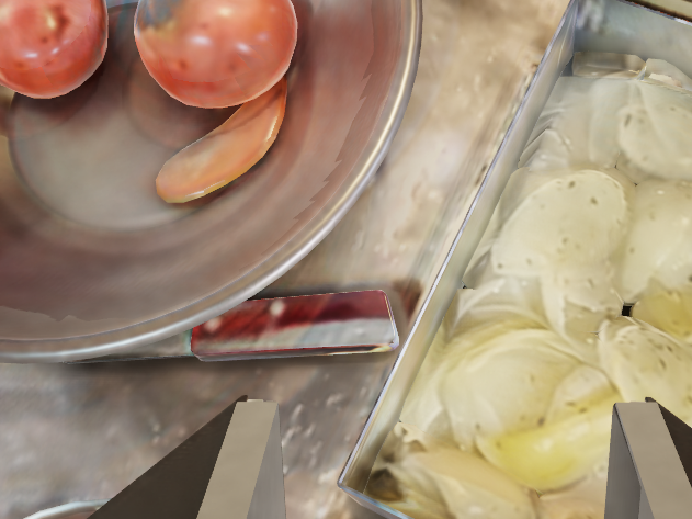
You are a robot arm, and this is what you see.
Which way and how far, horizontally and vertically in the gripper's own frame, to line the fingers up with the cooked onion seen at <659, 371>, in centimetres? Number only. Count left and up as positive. [-8.0, -8.9]
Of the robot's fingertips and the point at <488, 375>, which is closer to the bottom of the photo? the robot's fingertips
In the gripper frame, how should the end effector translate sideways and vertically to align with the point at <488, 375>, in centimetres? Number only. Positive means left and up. [-1.9, -9.0]
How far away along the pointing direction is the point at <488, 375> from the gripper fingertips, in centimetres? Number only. 18.6
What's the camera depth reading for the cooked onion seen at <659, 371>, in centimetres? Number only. 35.7
